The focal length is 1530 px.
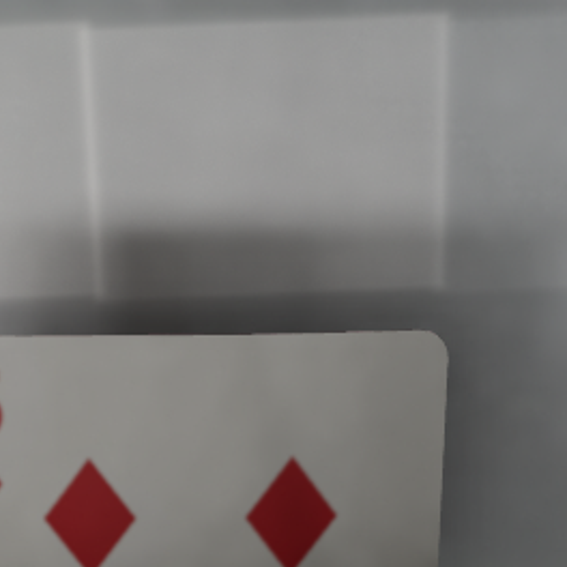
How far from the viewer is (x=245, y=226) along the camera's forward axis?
19.0 centimetres

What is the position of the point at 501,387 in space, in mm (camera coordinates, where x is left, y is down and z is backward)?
(-28, 13, -198)

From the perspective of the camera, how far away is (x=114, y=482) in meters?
0.164

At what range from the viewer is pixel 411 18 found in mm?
185

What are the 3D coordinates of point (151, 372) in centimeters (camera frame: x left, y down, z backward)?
(1.4, 0.9, -16.2)

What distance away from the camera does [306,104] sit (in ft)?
0.611

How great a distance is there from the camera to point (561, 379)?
19.8cm

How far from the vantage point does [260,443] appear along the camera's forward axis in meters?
0.165

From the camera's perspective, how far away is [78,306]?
0.191m

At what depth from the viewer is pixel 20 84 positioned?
0.600 feet

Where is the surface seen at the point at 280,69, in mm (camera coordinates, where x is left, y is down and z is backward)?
(0, -25, -185)

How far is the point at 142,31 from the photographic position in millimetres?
182
